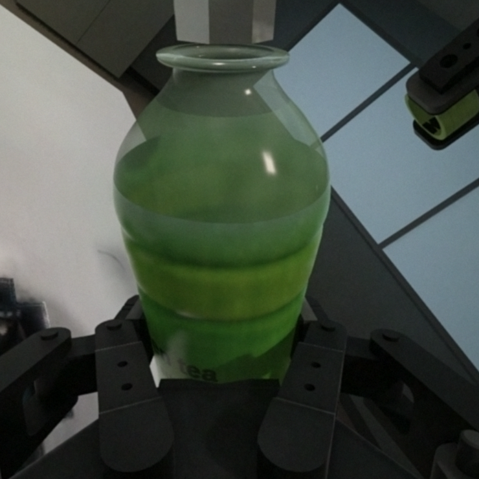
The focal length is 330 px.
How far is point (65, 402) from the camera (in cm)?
10.3
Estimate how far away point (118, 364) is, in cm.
8.2
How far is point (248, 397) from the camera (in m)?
0.079
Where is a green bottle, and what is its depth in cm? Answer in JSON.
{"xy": [210, 237], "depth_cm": 7.7}
